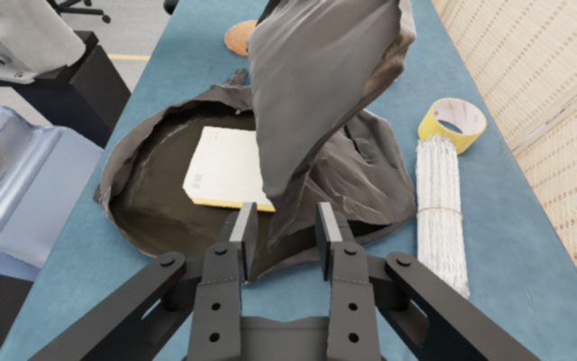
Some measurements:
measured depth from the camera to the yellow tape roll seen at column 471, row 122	44 cm
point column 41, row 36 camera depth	48 cm
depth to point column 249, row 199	37 cm
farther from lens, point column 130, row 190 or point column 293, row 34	point column 130, row 190
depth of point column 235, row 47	59 cm
